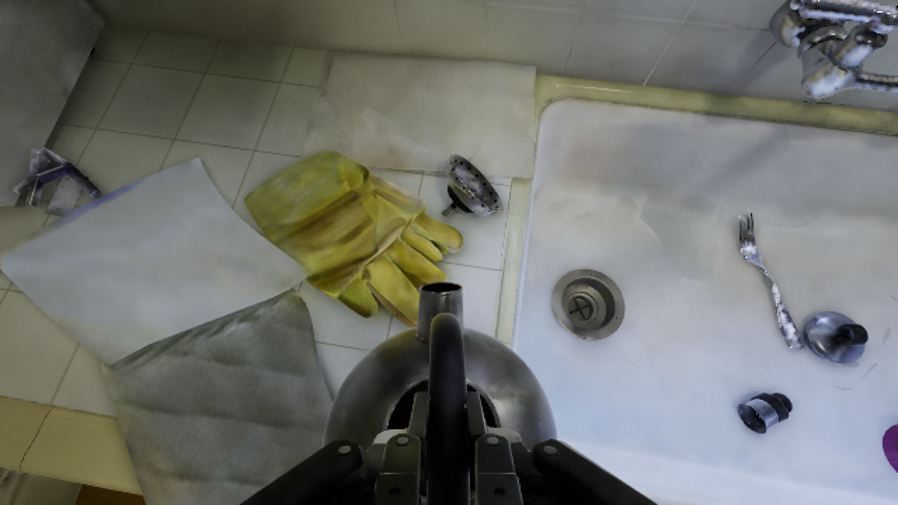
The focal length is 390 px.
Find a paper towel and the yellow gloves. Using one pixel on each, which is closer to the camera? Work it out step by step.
Paper towel: at (362, 125), depth ≈ 50.2 cm
Yellow gloves: at (330, 227), depth ≈ 41.4 cm
Depths: 41.4 < 50.2
Closer: yellow gloves
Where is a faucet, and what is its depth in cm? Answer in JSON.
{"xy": [824, 73], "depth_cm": 35.8}
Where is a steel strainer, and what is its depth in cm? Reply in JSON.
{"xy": [466, 191], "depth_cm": 40.8}
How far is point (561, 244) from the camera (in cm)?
64.4
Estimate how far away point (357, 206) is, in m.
0.42
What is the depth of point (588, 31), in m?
0.46
